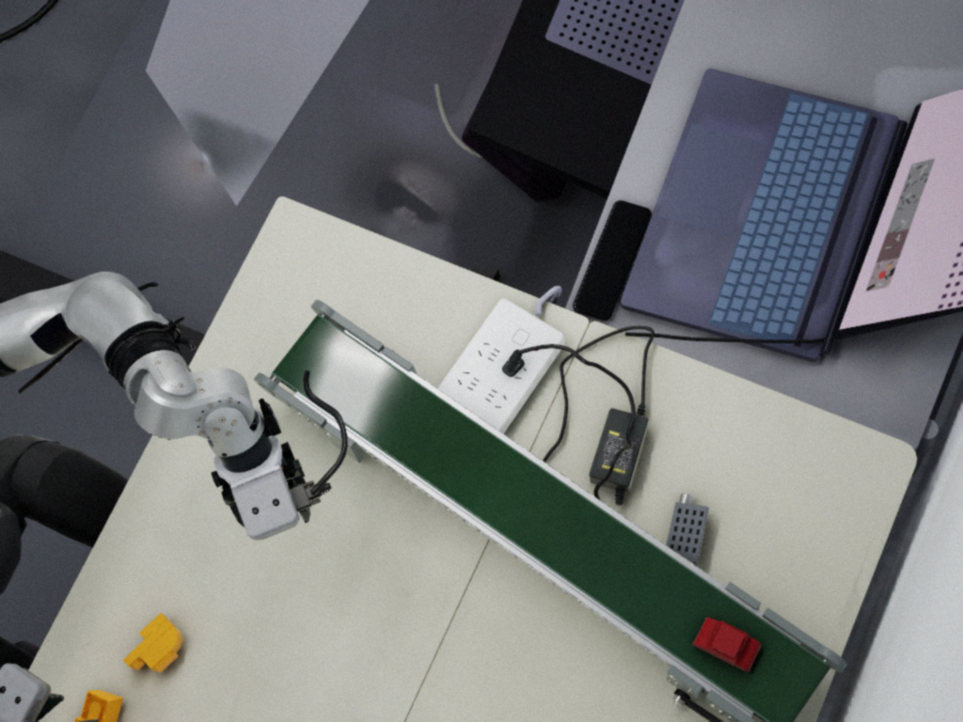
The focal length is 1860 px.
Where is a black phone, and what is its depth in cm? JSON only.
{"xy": [623, 225], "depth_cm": 220.0}
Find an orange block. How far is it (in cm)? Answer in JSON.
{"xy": [166, 644], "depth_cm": 195.0}
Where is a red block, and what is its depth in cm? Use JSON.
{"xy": [726, 641], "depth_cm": 183.5}
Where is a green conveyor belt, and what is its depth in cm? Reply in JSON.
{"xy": [494, 491], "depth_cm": 193.8}
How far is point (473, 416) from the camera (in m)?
1.965
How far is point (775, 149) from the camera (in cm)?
220.4
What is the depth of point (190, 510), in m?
2.026
